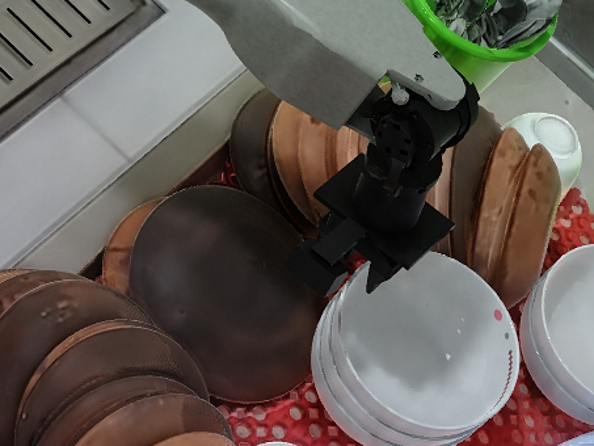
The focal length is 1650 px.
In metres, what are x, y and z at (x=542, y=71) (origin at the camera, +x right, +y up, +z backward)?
(0.268, 0.165, -1.799)

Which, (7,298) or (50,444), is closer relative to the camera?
(50,444)

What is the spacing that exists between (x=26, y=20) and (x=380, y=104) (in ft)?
4.766

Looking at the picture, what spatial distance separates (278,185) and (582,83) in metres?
0.747

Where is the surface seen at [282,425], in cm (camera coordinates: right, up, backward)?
(-1.3, -18.2, -147.5)

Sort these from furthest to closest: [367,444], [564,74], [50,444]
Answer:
[564,74]
[367,444]
[50,444]

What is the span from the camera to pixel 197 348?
1.429 metres

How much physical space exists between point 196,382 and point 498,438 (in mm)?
343

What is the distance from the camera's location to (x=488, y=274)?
152.4cm

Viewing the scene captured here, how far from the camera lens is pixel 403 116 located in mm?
1244

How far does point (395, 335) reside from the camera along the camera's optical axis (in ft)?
4.897

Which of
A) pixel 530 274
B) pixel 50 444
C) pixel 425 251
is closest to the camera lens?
pixel 50 444

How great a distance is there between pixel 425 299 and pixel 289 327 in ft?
0.426

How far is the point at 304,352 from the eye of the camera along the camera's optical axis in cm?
148.6

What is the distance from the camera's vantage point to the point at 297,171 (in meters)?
1.541

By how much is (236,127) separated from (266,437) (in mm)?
309

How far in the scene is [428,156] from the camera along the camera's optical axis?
1.252 m

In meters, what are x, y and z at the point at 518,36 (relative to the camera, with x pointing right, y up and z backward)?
(0.211, 0.178, -1.569)

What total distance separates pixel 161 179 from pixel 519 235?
0.336 m

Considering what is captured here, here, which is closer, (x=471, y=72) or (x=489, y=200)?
(x=489, y=200)

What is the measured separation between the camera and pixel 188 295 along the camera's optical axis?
1.433m

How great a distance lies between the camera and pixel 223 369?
143.7 cm

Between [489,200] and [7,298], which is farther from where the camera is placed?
[489,200]
